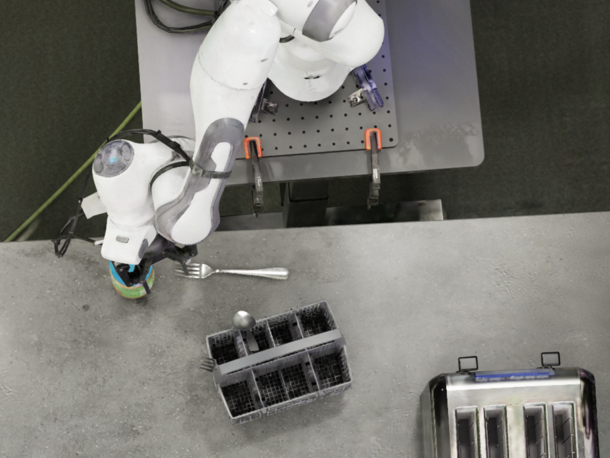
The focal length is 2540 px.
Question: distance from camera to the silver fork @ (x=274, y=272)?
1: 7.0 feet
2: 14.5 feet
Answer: 2

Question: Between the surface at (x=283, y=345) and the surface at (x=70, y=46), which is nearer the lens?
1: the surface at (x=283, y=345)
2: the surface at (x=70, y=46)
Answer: 1

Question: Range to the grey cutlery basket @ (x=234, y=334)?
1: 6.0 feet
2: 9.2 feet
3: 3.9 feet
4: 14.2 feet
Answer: 4

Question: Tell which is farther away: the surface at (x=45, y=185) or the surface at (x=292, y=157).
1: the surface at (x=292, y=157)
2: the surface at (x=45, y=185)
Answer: 2

